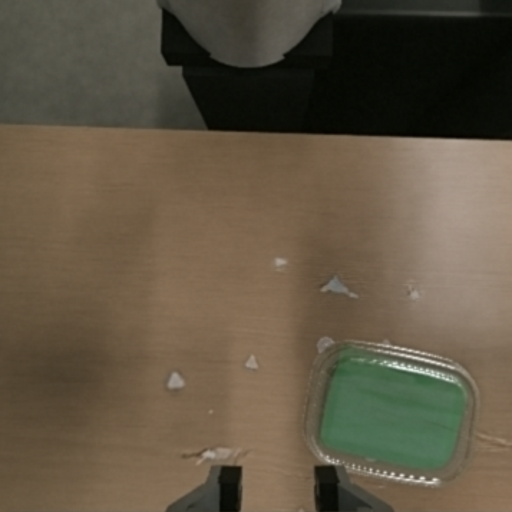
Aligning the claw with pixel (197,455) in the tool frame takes 77 mm left and 72 mm down.
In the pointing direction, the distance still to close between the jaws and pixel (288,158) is 144 mm.
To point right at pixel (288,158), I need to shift 14 mm right and 225 mm up.
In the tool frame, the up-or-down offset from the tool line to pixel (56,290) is 89 mm up.
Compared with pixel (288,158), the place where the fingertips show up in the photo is lower.
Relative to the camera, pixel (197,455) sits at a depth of 313 mm.
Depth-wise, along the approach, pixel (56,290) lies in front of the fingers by 155 mm.
